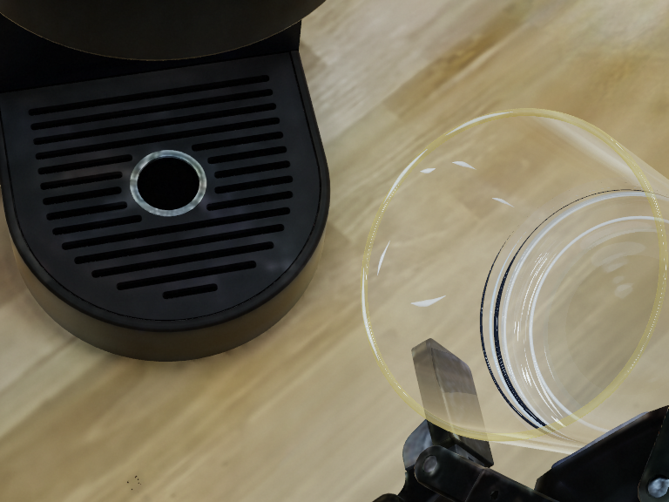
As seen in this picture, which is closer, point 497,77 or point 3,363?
point 3,363

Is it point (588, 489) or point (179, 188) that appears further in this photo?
point (179, 188)

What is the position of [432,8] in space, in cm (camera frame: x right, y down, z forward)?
(4.1, -10.2, 65.3)

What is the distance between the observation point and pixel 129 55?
39.3 centimetres

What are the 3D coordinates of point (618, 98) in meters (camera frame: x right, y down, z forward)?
(0.117, -0.063, 0.640)

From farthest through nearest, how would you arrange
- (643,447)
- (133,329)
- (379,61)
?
(379,61) → (133,329) → (643,447)

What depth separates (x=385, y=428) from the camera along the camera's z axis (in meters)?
0.57

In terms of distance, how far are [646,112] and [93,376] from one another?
0.821ft

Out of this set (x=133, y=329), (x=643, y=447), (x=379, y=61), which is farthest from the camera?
(x=379, y=61)

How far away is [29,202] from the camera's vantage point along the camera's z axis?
0.56m

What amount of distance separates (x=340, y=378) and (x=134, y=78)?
139mm

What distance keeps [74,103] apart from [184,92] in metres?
0.04

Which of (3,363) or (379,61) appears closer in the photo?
(3,363)

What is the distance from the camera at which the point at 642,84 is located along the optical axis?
644 millimetres

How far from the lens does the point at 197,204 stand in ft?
1.86

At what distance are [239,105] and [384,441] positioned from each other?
138 millimetres

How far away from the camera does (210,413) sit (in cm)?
56.3

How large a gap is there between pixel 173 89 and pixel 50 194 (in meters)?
0.06

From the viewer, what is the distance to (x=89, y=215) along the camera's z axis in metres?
0.56

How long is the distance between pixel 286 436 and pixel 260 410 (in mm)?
14

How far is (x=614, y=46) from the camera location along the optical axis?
652 millimetres

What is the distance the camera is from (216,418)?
562 mm

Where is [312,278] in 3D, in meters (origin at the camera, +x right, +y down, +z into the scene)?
(-0.008, 0.010, 0.588)
